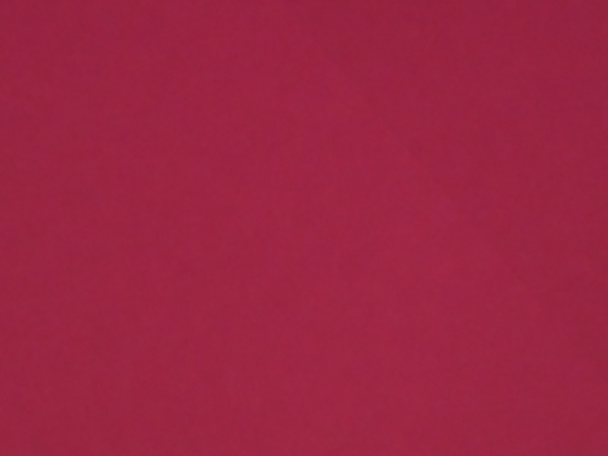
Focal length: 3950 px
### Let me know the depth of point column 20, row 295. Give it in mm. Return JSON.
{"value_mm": 580}

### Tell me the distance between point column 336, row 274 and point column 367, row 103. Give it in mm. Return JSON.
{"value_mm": 33}

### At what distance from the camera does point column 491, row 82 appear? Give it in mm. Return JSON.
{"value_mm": 601}

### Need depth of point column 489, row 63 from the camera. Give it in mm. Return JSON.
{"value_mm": 604}

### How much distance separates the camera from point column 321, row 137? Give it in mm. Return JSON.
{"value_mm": 595}

